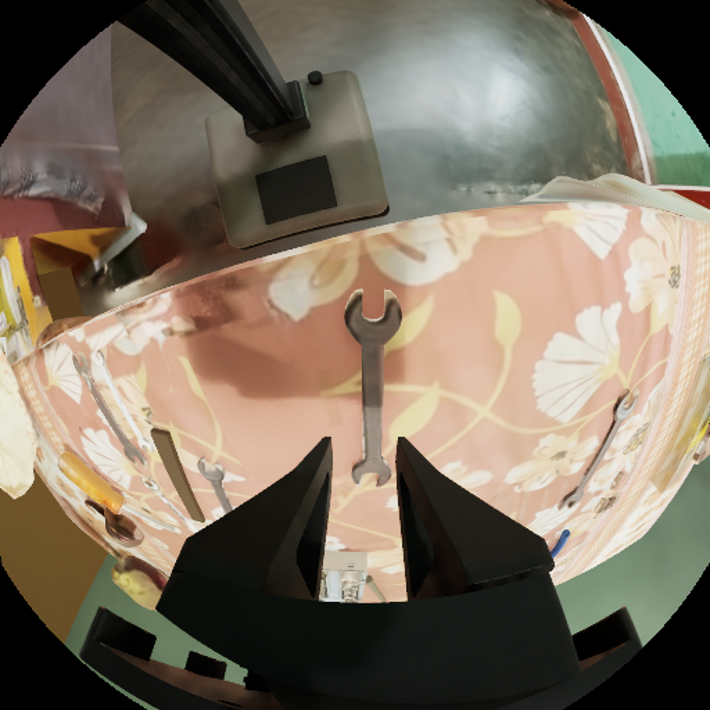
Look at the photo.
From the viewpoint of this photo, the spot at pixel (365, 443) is 15.5cm away.
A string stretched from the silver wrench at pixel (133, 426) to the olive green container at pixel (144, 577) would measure 40.5cm.
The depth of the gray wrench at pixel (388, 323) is 12.6cm.
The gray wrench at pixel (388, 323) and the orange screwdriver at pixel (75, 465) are 34.5cm apart.
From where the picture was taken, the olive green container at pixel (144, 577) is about 28.2cm away.
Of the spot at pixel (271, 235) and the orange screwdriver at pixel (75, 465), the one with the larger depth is the spot at pixel (271, 235).
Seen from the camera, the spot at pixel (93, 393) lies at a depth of 15.1cm.
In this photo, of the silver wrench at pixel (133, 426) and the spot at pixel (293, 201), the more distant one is the spot at pixel (293, 201).
